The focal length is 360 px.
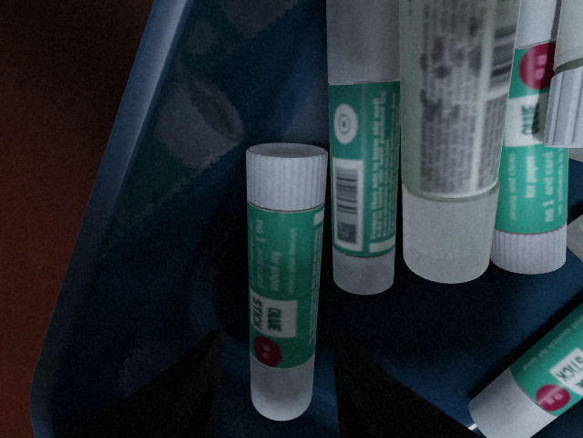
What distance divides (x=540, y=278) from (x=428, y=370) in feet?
0.170

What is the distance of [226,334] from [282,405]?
3.4 centimetres

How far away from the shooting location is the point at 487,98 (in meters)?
0.075

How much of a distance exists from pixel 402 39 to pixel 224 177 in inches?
2.24

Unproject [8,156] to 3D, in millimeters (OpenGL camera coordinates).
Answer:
(-98, 22, -124)

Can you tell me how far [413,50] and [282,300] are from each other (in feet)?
0.236

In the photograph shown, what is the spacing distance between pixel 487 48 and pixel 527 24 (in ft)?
0.058

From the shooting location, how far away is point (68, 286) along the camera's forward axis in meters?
0.064

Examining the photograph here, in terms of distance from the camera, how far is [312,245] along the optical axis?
10.2cm

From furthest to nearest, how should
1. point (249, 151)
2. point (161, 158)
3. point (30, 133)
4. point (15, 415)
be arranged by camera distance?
1. point (15, 415)
2. point (30, 133)
3. point (249, 151)
4. point (161, 158)

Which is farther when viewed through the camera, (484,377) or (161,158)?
(484,377)

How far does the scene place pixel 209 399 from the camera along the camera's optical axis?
0.097 metres

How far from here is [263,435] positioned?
12.8 cm

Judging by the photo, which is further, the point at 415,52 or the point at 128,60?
the point at 128,60

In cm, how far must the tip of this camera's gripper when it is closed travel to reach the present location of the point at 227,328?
3.3

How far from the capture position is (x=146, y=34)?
4.8cm

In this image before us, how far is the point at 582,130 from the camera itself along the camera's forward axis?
0.224ft

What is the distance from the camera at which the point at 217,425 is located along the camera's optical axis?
12.3 cm

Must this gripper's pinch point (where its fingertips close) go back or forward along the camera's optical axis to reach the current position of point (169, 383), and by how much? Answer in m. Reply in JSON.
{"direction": "back", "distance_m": 0.040}

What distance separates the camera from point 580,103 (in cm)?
6.8

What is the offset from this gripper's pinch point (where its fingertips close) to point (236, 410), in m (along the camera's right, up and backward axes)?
(-0.016, -0.029, -0.017)

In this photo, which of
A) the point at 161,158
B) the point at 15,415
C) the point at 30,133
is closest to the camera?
the point at 161,158

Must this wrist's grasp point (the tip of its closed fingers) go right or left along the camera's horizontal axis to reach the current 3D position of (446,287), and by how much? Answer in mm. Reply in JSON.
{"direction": "right", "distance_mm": 58}

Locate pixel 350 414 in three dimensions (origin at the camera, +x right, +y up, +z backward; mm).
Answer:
(16, -52, -96)

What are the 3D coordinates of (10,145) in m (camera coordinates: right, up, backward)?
(-0.096, 0.025, -0.123)

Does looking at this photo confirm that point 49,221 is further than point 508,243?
Yes

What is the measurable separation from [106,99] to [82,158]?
2.3 centimetres
